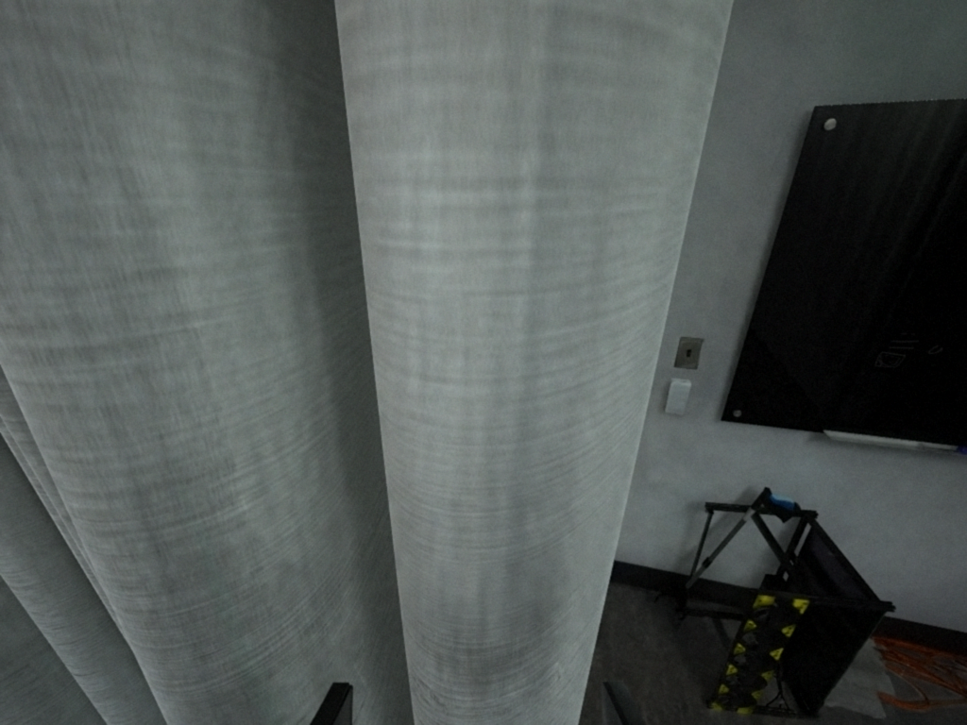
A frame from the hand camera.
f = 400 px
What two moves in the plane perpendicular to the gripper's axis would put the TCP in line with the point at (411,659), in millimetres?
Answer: left by 32, down by 11
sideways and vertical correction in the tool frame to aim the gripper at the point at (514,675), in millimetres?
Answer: right by 15, down by 11
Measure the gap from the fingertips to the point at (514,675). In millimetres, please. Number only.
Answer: 33
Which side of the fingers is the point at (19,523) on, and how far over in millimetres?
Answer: left by 279
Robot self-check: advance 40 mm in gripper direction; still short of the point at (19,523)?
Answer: yes
